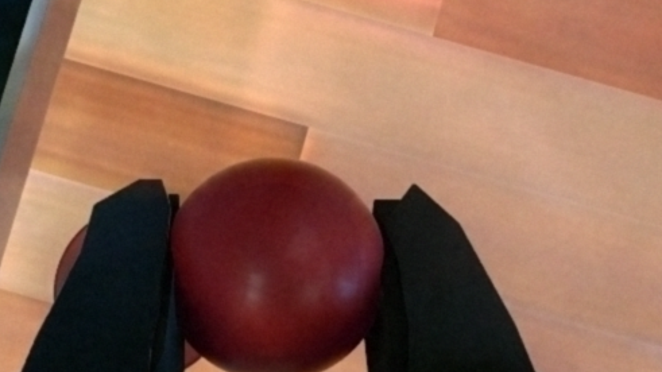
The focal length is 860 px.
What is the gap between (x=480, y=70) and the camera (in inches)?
8.70

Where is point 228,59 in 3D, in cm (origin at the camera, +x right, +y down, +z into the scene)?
(-2.6, -3.2, 21.5)

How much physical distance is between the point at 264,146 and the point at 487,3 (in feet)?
0.22

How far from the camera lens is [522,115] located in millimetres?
221

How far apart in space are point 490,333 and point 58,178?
137mm

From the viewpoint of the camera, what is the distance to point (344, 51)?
218 mm

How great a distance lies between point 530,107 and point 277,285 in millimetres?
135

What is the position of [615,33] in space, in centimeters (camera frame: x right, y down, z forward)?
(7.1, -3.9, 22.5)

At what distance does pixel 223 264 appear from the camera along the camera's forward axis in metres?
0.10

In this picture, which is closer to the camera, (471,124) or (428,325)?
(428,325)

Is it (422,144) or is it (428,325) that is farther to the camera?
(422,144)

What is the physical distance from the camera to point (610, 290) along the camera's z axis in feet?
0.72

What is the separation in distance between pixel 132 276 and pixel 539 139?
0.463 feet

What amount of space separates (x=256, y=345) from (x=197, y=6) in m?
0.13

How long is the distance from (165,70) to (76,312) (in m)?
0.12

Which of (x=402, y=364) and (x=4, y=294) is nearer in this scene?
(x=402, y=364)

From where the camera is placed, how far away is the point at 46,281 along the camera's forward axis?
20.6 centimetres

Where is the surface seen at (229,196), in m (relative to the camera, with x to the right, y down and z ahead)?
(-0.013, 0.001, 0.108)

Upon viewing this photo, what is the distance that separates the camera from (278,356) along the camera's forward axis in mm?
107

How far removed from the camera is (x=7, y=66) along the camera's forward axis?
1.057ft

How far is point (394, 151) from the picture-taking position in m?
0.22
